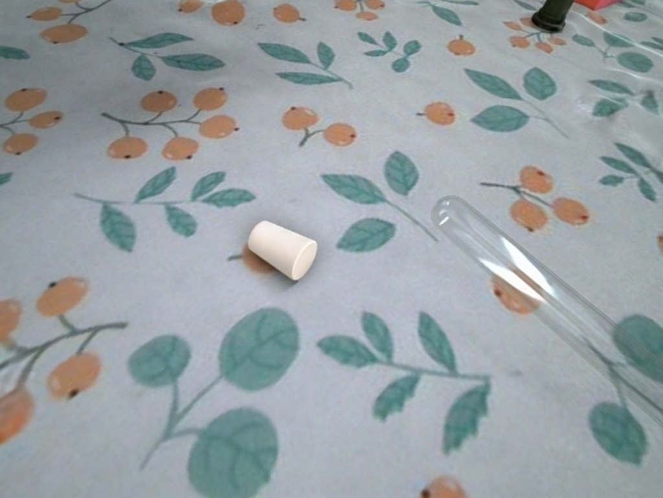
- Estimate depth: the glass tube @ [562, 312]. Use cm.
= 13.8
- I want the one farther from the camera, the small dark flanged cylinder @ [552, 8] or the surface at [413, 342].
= small dark flanged cylinder @ [552, 8]
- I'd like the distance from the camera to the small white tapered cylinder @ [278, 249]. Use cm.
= 14.1
